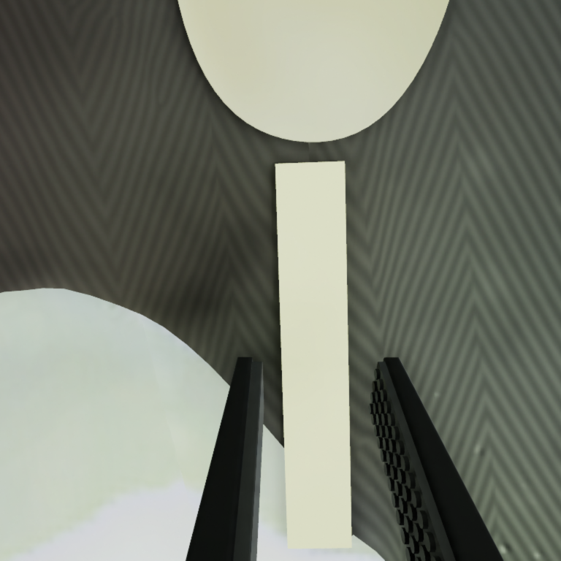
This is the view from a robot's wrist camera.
[INFO] the spot at pixel <291, 448> depth value: 14 centimetres.
[INFO] nearest pick (the spot at pixel <390, 434>, the cream strip at <307, 321>): The spot at pixel <390, 434>.
[INFO] depth of the spot at pixel <160, 286>: 14 centimetres.
[INFO] the spot at pixel <533, 351> range from camera: 14 centimetres.
[INFO] the cream strip at <307, 321>–the spot at pixel <482, 484> distance: 9 centimetres.
[INFO] the spot at pixel <80, 140> → the spot at pixel <291, 448> length: 14 centimetres.
[INFO] line length the spot at pixel <533, 351> to the spot at pixel <160, 286>: 14 centimetres.
[INFO] sensor-to-spot at pixel <80, 140> distance: 14 centimetres.
